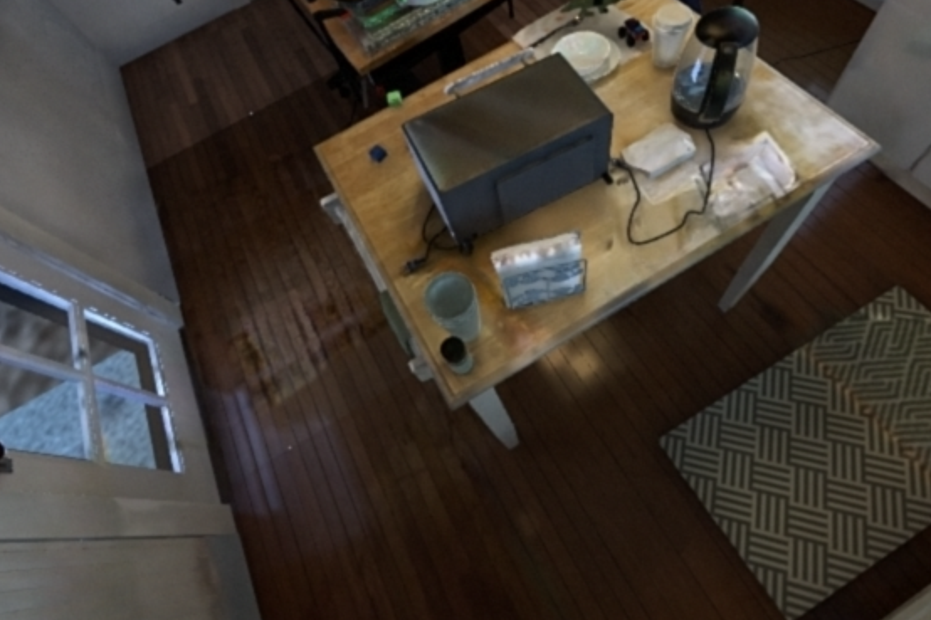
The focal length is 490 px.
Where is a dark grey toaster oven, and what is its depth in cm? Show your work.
Pixel: (545, 125)
Edge pixels: (425, 183), (601, 99)
Apparent size = √((601 − 425)² + (183 − 99)²) = 195 px
Physical size ≈ 36.3 cm
Depth = focal length × physical size / apparent size = 490 × 36.3 / 195 = 91.2 cm
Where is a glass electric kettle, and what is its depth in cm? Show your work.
Pixel: (721, 79)
Edge pixels: (680, 54), (751, 78)
Apparent size = √((751 − 680)² + (78 − 54)²) = 75 px
Physical size ≈ 14.5 cm
Depth = focal length × physical size / apparent size = 490 × 14.5 / 75 = 94.7 cm
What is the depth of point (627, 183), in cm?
106.6
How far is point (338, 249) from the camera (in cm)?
224.5
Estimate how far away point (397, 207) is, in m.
1.139
